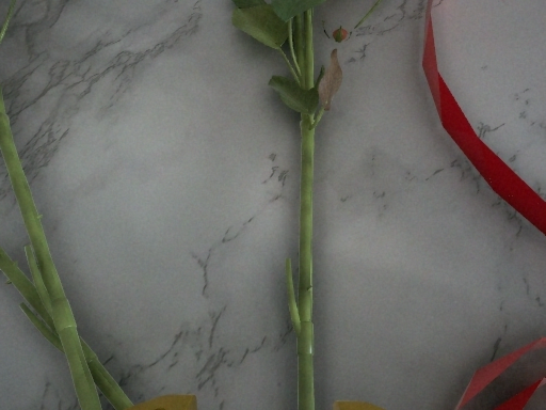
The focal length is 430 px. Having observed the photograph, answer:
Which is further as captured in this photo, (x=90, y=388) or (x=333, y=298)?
(x=333, y=298)

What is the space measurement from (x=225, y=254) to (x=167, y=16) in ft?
0.46

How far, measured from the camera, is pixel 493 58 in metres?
0.21

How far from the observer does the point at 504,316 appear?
152mm

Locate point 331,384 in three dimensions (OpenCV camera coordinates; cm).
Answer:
(1.9, 6.0, 14.5)

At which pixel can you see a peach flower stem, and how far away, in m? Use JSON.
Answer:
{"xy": [265, 29], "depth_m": 0.207}

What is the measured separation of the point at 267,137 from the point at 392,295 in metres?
0.09

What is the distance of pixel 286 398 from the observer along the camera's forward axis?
5.65 inches

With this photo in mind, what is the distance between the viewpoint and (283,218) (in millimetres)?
174

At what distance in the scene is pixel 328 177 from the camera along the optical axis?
0.594 ft

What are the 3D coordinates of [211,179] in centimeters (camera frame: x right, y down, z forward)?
(-2.6, -1.1, 18.3)

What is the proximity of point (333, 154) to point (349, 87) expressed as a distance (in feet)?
0.13

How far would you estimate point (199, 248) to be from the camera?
0.555ft

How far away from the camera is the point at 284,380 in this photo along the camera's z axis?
14.6 cm

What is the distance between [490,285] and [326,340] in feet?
0.21

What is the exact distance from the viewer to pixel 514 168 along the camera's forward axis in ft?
0.59

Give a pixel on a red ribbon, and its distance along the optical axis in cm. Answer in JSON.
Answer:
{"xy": [488, 164], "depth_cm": 17.0}

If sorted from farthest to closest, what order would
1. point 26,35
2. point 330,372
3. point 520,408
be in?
point 26,35 > point 330,372 > point 520,408

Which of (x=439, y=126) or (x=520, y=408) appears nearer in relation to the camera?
(x=520, y=408)
